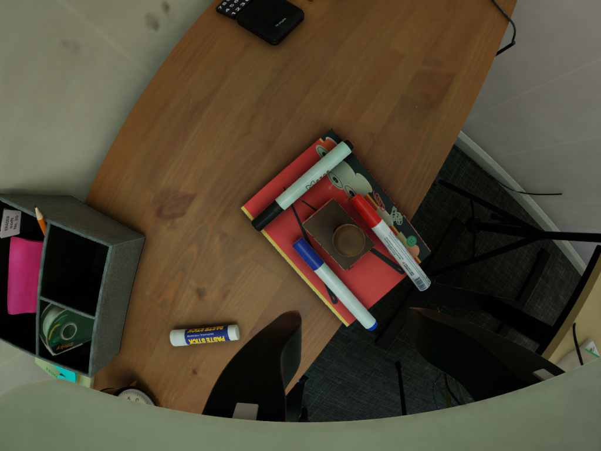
In the actual world, the glue stick near [233, 333] is how far from the black case near [256, 20], in millimeters?
365 millimeters

Straight-line distance, the wooden stamp near [334, 239] to the marker near [387, 235], in millimeters?
86 millimeters

Can you tell me whether the marker near [387, 235] or the wooden stamp near [334, 239] is closer to the camera?
The wooden stamp

what depth is point [83, 313] at
In millimeters, please.
244 millimeters

Find the difference in distance from the camera, the glue stick near [233, 333] versus point [259, 345]. In millimeters, please.
214 millimeters

